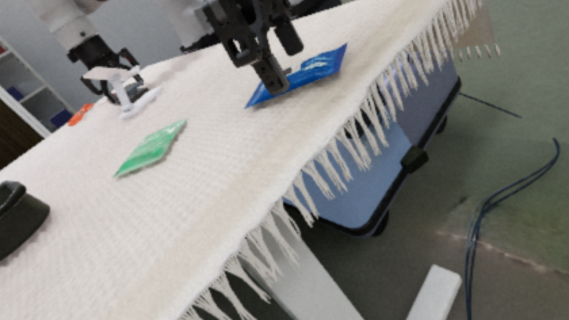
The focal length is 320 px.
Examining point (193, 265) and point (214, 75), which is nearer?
point (193, 265)

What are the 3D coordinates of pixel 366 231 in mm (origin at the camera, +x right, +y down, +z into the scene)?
(218, 180, 881)

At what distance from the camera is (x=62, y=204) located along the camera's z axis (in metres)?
0.45

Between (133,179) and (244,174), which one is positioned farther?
(133,179)

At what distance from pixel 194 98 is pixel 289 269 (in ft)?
1.00

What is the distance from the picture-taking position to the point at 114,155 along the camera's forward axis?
503 mm

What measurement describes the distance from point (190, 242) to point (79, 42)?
0.73m

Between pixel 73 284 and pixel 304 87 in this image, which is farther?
pixel 304 87

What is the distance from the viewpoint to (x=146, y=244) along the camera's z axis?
253mm

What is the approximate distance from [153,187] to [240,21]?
192 millimetres

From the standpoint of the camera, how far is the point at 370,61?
28.8 cm

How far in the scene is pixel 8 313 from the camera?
11.23 inches

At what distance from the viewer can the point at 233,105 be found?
1.287 ft

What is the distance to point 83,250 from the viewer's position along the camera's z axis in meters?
0.30

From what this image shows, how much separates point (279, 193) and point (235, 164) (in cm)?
7.5

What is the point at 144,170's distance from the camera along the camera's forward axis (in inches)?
15.00

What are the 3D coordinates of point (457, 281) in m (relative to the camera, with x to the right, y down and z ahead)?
(0.416, 0.282, 0.813)
